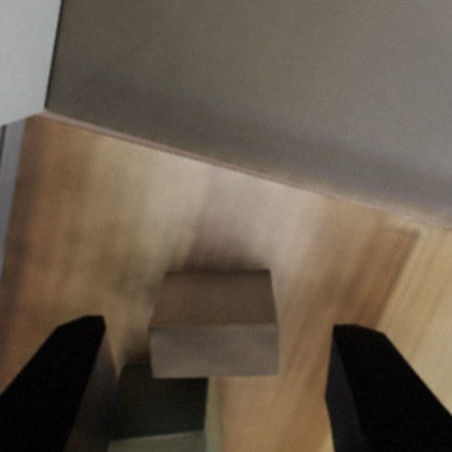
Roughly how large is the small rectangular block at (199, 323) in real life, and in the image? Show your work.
Real size: about 2.9 cm
Endpoints: (149, 323), (278, 323)
Apparent size = 278 - 149 = 129 px
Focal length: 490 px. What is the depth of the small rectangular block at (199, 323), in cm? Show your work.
Distance = focal length * real size / apparent size = 490 * 2.9 / 129 = 11.0 cm
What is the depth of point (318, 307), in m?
0.140
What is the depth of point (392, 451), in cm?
7.8
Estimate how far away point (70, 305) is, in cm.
14.0
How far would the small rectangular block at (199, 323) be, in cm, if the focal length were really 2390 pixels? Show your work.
Distance = focal length * real size / apparent size = 2390 * 2.9 / 129 = 53.7 cm
